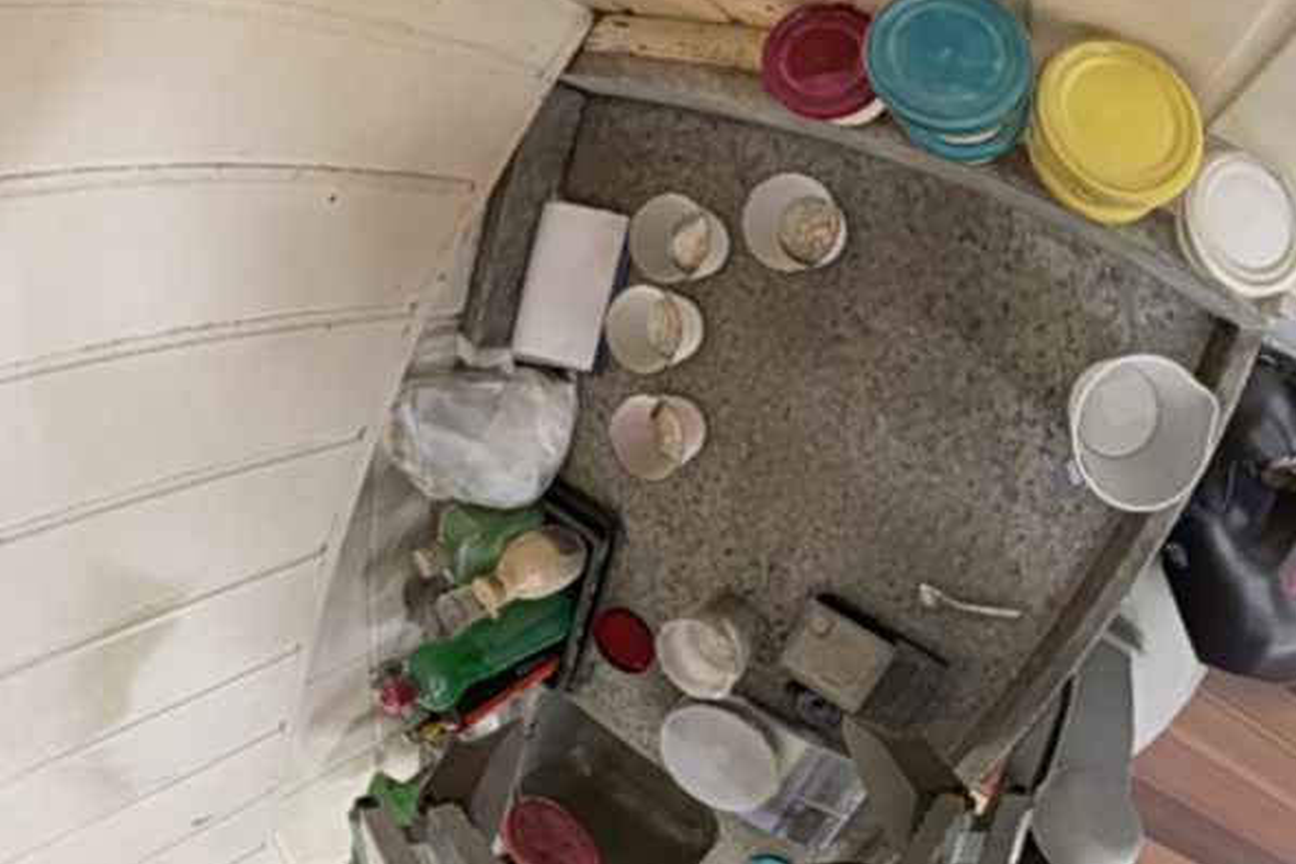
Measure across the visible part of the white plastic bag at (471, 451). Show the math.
Real size ≈ 12.9 cm
Edge pixels: (465, 501), (483, 373)
Size in pixels = √((483 - 465)² + (501 - 373)²) = 129 px
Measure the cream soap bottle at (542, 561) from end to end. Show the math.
Real size ≈ 6.5 cm
Edge pixels: (525, 535), (561, 588)
Size in pixels = √((561 - 525)² + (588 - 535)²) = 64 px
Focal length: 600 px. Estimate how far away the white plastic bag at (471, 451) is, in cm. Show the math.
Depth = focal length · real size / size in pixels = 600 · 12.9 / 129 = 60.0 cm
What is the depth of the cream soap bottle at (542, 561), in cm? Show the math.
Depth = focal length · real size / size in pixels = 600 · 6.5 / 64 = 60.9 cm
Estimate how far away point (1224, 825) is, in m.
0.94
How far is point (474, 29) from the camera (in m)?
0.34
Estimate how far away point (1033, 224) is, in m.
0.35
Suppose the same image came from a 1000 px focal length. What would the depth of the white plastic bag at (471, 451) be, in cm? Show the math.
Depth = focal length · real size / size in pixels = 1000 · 12.9 / 129 = 100.0 cm
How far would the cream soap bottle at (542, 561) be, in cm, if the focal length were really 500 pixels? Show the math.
Depth = focal length · real size / size in pixels = 500 · 6.5 / 64 = 50.8 cm
